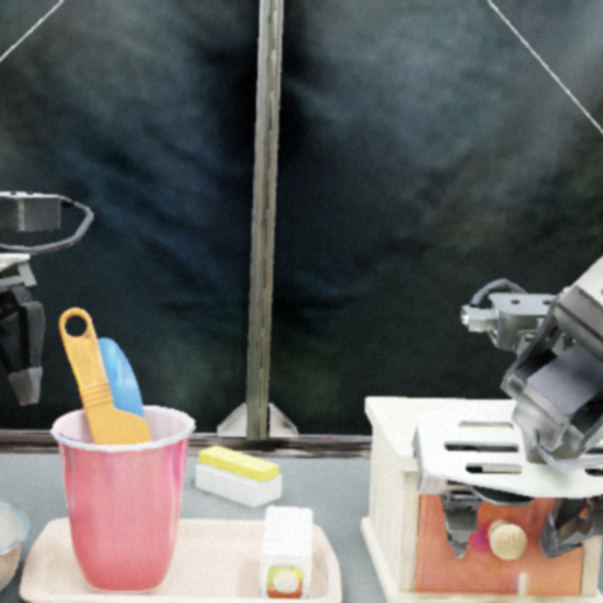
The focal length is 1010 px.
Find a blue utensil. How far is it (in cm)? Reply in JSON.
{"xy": [112, 359], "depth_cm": 74.8}
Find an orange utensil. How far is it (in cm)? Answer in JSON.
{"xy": [131, 425], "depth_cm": 72.9}
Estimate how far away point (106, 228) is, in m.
0.99
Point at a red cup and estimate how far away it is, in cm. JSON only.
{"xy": [130, 549], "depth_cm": 68.3}
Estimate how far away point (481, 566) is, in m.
0.69
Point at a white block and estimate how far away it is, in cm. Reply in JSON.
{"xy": [293, 535], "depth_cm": 70.6}
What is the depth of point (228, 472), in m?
0.90
